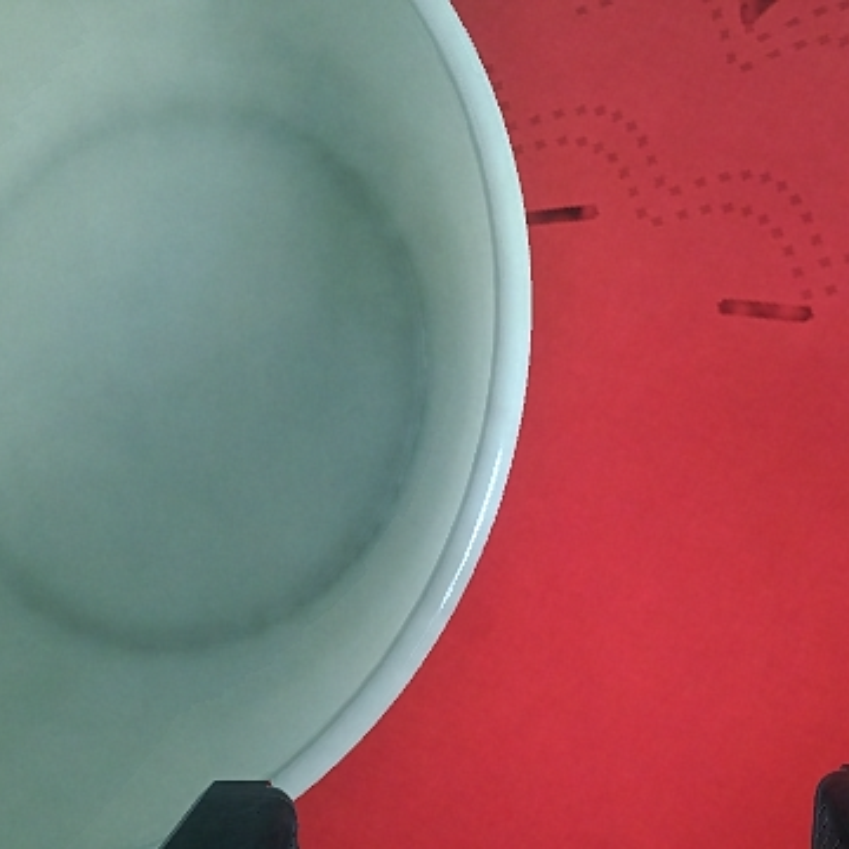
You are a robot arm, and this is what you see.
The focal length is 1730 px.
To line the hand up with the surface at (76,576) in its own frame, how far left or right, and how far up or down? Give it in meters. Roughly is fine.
The in-plane displacement from the gripper axis to the surface at (76,576) amounts to 0.06 meters to the left and 0.03 meters down.

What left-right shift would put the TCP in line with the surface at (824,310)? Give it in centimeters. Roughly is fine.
The lateral shift required before the jaws line up with the surface at (824,310) is 4 centimeters to the right.

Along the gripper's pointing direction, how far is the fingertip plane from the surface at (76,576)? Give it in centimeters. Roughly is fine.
Only counting the approach direction, the surface at (76,576) is forward of the fingertip plane by 12 centimeters.

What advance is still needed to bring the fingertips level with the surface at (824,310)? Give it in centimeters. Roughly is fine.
The gripper's remaining advance to be level with the surface at (824,310) is 11 centimeters.

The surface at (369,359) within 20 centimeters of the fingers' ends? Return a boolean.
true

